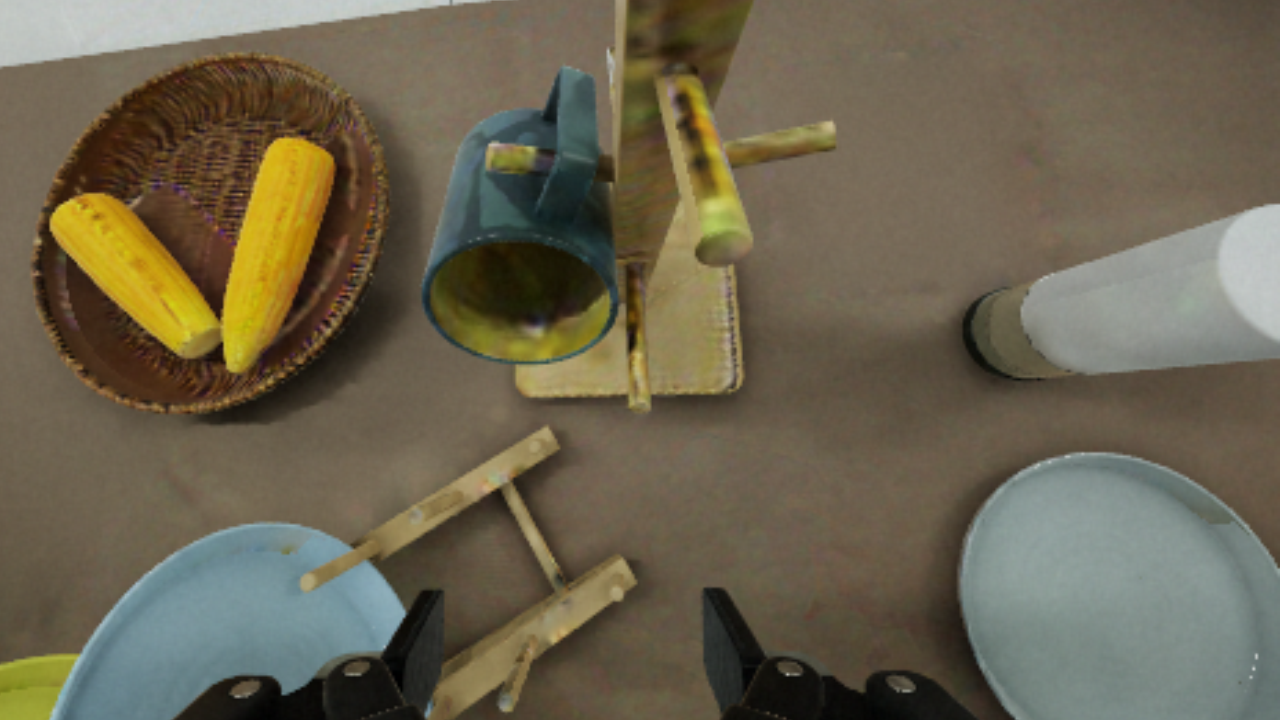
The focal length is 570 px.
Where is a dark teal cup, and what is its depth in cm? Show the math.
Location: (500, 274)
Edge pixels: (504, 110), (526, 364)
Span in the image = sqrt((526 - 504)**2 + (364 - 110)**2) = 255 px
Actual span ~ 11.7 cm
Distance = focal length * actual span / span in the image = 570 * 11.7 / 255 = 26.2 cm
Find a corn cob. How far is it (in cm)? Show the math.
Location: (142, 271)
Edge pixels: (69, 201), (214, 347)
Span in the image = sqrt((214 - 69)**2 + (347 - 201)**2) = 206 px
Actual span ~ 14.9 cm
Distance = focal length * actual span / span in the image = 570 * 14.9 / 206 = 41.2 cm
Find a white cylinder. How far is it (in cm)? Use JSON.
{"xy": [1016, 335], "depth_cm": 34.8}
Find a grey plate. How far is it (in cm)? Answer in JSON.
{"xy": [1126, 555], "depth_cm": 35.7}
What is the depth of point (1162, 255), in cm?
25.7
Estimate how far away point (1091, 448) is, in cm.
37.9
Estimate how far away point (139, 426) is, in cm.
43.8
